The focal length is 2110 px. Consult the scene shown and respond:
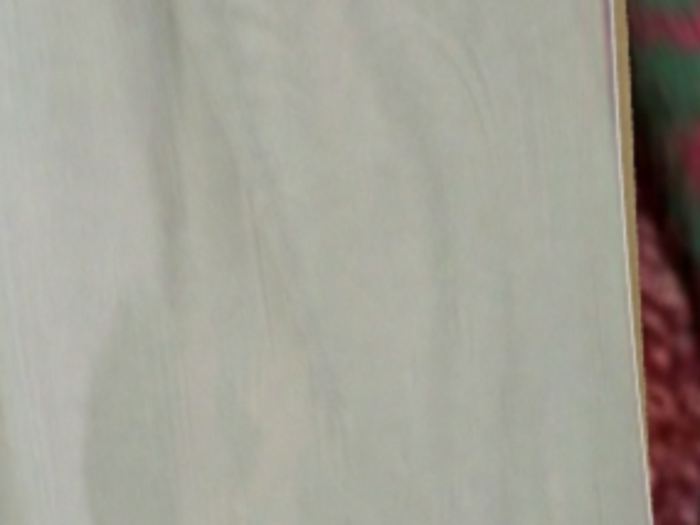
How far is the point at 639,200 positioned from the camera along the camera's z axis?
22.85 inches

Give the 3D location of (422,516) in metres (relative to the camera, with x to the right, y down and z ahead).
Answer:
(0.011, 0.038, 0.320)

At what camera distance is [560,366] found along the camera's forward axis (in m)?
0.383

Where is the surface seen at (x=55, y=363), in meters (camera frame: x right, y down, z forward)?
(-0.033, 0.011, 0.236)

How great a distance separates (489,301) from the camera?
1.164 ft

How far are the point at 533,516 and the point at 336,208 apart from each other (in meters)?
0.084

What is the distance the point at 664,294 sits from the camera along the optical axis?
57.8 centimetres

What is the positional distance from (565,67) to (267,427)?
0.147 metres

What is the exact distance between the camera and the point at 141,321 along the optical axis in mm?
253

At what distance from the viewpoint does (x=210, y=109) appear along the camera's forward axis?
275mm

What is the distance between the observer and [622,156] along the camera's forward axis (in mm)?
443

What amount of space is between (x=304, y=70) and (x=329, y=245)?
0.025m

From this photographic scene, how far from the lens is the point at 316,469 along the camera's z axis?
0.951 ft

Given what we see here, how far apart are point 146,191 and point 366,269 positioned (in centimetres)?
6.1

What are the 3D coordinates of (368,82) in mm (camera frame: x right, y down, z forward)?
(3, -27, 320)

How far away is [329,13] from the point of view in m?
0.310
